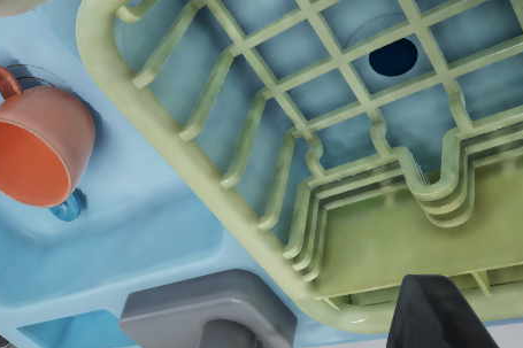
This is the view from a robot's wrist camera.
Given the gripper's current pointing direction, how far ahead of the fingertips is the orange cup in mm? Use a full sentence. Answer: In the pointing direction, the distance still to close between the jaws and the orange cup is 132 millimetres.
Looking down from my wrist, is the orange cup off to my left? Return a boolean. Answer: true
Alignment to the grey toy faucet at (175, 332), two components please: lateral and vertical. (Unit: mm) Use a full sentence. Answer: For the TCP to aim directly at the grey toy faucet, the required in-plane correction is 7 millimetres left and 125 millimetres down.
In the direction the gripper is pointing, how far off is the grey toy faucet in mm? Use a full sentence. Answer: Only counting the approach direction, the grey toy faucet is forward of the fingertip plane by 100 millimetres.
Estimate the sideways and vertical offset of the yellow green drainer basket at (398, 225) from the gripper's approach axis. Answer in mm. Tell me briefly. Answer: Shift 86 millimetres right and 57 millimetres down.
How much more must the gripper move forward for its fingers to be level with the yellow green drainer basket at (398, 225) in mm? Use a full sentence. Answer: The approach depth from the fingertips to the yellow green drainer basket at (398, 225) is about 93 millimetres.
